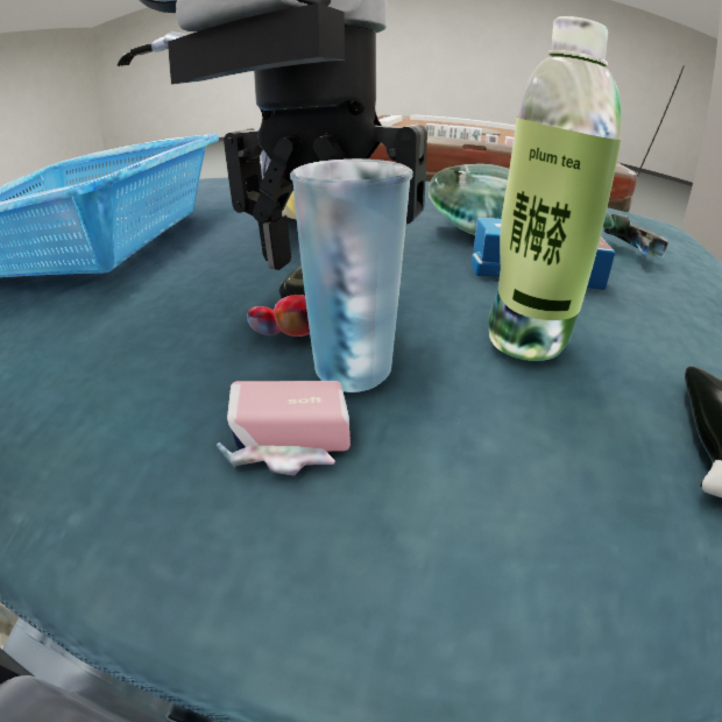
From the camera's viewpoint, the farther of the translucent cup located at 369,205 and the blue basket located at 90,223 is the blue basket.
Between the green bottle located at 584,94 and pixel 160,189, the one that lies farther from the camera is pixel 160,189.
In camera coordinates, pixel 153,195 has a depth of 393 mm.
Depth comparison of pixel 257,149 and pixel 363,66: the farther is pixel 257,149.
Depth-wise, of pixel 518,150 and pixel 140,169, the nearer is pixel 518,150.
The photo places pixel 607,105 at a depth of 155 mm.
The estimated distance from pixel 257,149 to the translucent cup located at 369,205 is 147 mm.
